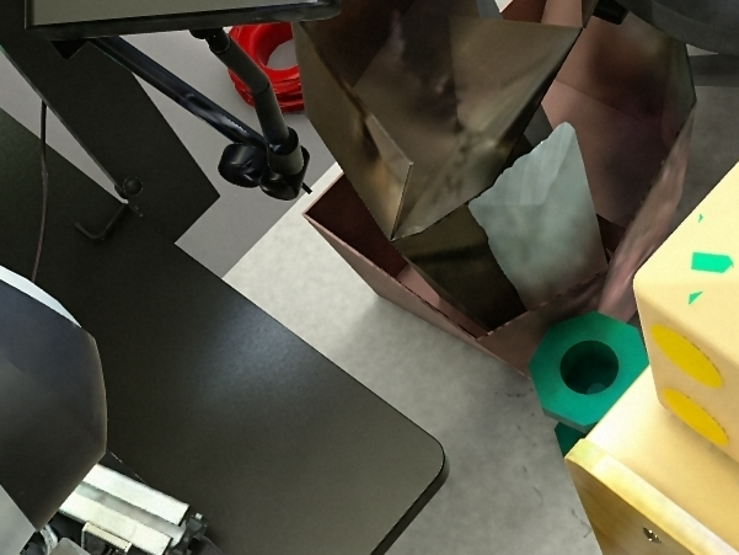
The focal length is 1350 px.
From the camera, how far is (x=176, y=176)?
1.130 metres

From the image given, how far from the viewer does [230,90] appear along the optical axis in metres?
2.057

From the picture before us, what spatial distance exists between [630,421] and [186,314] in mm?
520

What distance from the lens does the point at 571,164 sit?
1.397 m

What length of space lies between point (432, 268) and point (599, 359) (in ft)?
0.990

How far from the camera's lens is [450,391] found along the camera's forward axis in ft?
5.693

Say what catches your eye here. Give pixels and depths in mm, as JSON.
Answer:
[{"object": "tall brown box", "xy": [403, 113], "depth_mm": 1287}]

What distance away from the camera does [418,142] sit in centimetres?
126.8

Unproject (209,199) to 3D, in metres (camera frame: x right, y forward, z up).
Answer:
(-0.138, 1.178, 0.067)

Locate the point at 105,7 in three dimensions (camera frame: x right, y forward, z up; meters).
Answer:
(-0.138, 0.713, 0.140)

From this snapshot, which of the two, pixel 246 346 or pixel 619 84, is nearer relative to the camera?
pixel 246 346

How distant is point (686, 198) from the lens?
69.67 inches

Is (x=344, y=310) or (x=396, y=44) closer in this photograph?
(x=396, y=44)

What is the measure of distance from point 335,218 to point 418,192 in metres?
0.412

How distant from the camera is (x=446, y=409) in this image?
5.662 feet

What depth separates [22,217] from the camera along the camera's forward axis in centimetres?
113.3

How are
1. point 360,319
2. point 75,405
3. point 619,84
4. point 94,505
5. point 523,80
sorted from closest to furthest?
point 75,405 → point 94,505 → point 523,80 → point 619,84 → point 360,319

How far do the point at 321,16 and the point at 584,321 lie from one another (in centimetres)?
85.1
